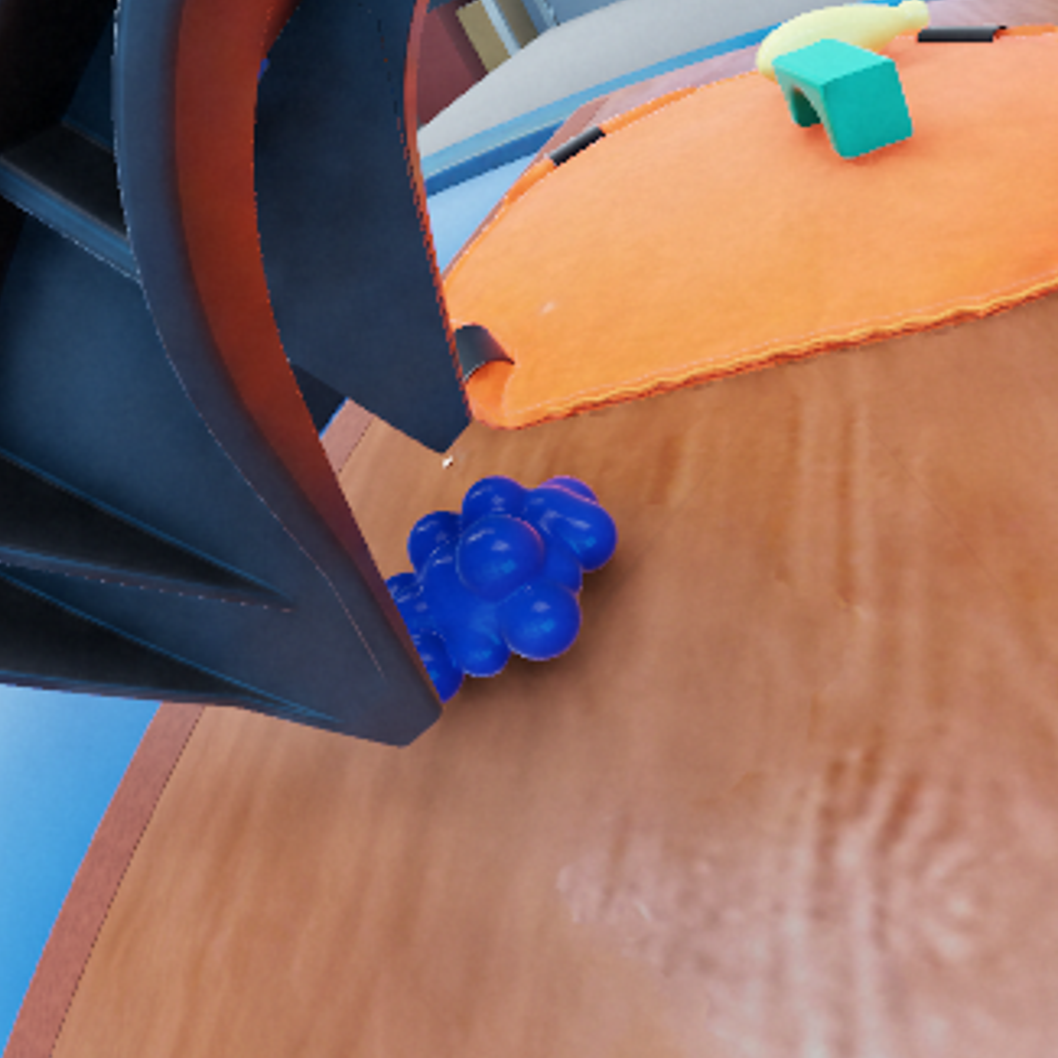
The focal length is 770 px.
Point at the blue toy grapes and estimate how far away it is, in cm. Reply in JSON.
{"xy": [502, 600], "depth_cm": 14.4}
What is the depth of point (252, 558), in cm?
8.0
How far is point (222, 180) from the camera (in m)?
0.050
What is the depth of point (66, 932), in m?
0.145
